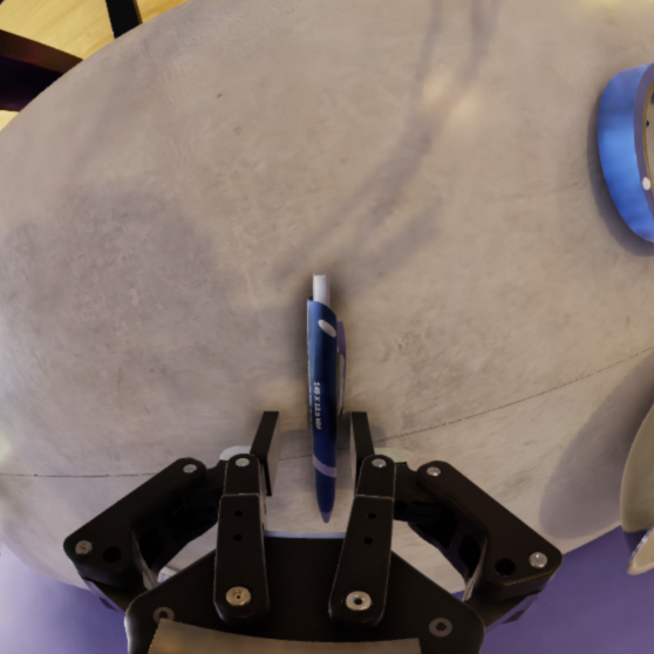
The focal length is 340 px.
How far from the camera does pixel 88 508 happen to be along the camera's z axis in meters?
0.202

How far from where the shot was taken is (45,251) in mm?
129

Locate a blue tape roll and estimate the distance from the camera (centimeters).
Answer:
(624,127), 8.6 centimeters

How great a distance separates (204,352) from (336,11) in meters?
0.155

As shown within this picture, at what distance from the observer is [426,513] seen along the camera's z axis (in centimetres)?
10.3

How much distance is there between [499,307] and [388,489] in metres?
0.090

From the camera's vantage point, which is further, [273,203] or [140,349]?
[140,349]

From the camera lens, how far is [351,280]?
134 millimetres

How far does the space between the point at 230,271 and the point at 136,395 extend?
0.285 feet

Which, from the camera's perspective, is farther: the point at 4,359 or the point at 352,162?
the point at 4,359

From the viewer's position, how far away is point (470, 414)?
0.157 m

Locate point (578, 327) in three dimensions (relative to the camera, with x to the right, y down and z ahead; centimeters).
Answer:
(12.5, 0.1, 13.9)

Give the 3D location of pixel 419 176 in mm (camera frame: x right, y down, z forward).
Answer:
(35, -57, 118)

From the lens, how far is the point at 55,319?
0.142 metres

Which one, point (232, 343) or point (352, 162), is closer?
point (352, 162)

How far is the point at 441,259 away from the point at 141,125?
0.136 m

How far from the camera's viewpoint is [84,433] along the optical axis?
17.0 centimetres

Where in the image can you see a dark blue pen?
(324,396)

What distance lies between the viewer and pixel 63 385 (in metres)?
0.157
